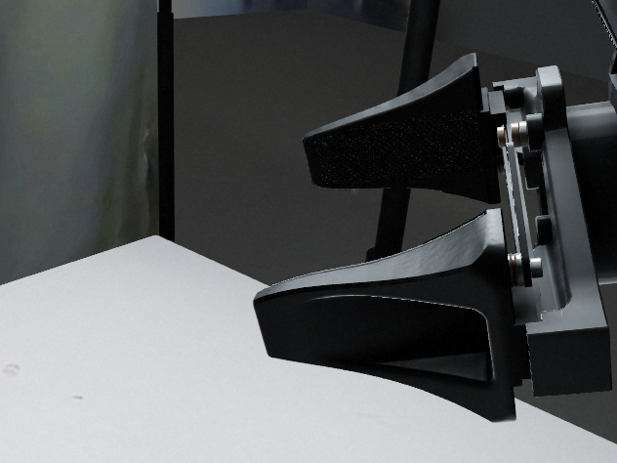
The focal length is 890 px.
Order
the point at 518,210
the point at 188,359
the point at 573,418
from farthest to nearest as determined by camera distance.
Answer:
1. the point at 573,418
2. the point at 188,359
3. the point at 518,210

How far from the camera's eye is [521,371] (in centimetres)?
22.3

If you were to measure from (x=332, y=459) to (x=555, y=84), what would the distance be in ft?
1.52

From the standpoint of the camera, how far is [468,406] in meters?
0.24

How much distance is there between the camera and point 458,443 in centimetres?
69.6

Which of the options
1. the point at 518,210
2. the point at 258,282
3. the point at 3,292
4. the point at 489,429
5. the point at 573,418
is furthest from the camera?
the point at 573,418

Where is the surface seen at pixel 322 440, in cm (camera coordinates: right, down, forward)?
(1.1, 16.0, 68.4)

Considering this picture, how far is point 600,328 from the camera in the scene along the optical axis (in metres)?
0.21

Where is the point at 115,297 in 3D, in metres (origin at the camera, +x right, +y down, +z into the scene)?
(-0.185, 0.063, 0.864)

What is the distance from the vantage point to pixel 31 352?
2.492 ft

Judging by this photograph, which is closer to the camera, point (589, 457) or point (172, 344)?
point (589, 457)

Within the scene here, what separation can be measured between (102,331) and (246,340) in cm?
12.8

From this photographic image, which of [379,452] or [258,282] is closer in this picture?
[379,452]

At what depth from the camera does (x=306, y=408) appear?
2.366 ft

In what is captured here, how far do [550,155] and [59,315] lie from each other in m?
0.65

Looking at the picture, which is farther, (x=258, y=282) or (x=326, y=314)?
(x=258, y=282)

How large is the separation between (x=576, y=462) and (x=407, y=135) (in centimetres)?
45.0

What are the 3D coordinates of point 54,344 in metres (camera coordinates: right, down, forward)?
(-0.218, 0.097, 0.774)

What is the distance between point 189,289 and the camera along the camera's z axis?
895mm

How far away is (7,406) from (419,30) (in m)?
0.59

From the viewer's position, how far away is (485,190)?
1.118ft

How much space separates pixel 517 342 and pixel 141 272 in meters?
0.74

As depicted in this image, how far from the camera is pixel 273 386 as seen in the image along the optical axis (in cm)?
74.7
